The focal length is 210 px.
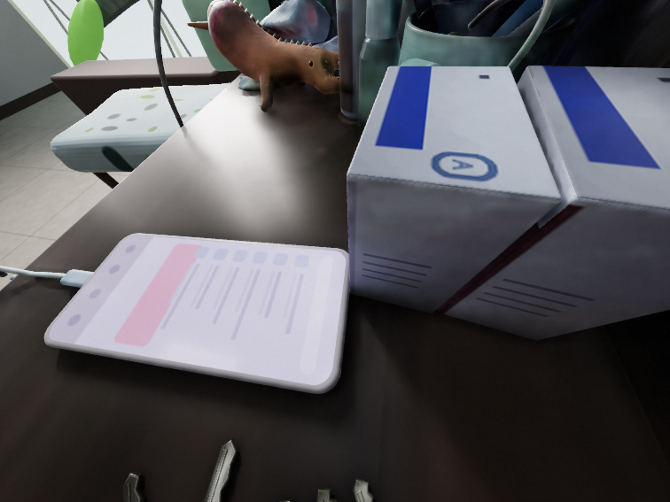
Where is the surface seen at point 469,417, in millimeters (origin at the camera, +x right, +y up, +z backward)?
(55, -69, -85)

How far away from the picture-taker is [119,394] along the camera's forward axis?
3.86 inches

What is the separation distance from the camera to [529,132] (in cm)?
5.4

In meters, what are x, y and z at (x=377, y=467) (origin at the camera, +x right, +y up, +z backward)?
(0.016, -0.084, -0.079)

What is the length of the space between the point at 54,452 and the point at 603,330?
0.254 m

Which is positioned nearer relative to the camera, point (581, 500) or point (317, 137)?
point (581, 500)

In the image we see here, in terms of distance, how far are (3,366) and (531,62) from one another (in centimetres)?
32.2

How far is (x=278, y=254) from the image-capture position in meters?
0.124

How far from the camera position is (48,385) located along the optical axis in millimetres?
102

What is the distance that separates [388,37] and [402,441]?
0.241m

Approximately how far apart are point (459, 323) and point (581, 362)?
5.0cm

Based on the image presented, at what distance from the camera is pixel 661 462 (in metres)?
0.075

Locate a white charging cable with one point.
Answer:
(77, 279)

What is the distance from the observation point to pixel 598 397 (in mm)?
86

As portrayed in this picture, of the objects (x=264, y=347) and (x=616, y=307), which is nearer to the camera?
(x=616, y=307)

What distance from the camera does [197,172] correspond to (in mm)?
192

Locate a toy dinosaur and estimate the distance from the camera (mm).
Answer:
[243, 31], 218 mm

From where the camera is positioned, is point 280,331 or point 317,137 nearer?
point 280,331

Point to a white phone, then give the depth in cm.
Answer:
(195,304), 11.1 cm

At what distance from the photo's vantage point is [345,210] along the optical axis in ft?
0.502
